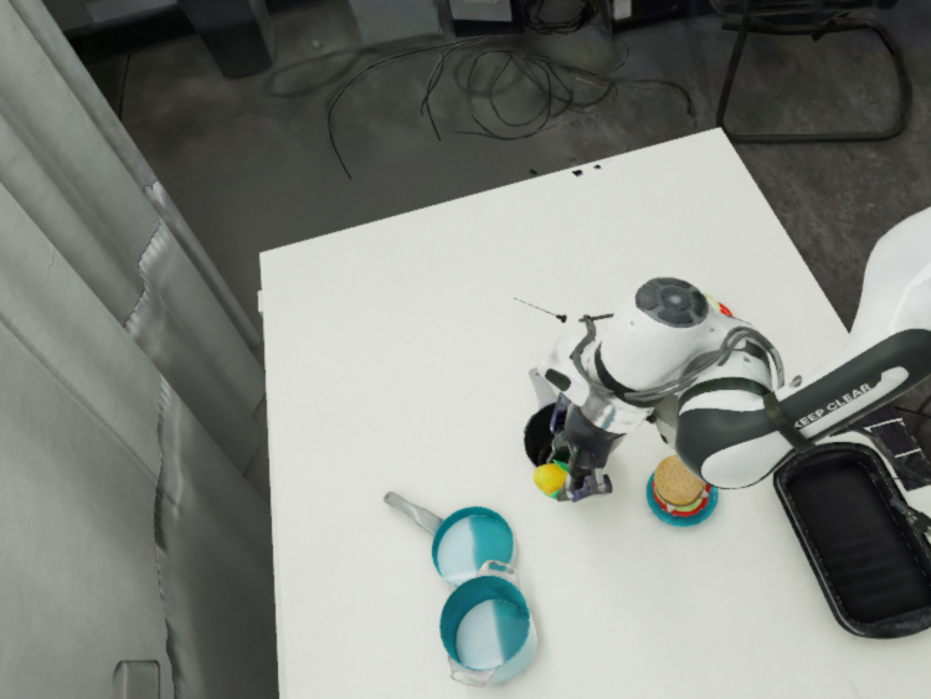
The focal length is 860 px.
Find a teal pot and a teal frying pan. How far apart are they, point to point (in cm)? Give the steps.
Teal pot: pixel (494, 644), depth ≈ 111.9 cm
Teal frying pan: pixel (459, 558), depth ≈ 119.9 cm
Offset across the image ≈ 9.7 cm
Depth offset = 119.9 - 111.9 = 8.0 cm
Total distance = √(offset across the image² + depth offset²) = √(9.7² + 8.0²) = 12.6 cm
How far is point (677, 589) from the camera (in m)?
1.135
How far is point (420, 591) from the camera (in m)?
1.180
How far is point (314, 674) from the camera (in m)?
1.128
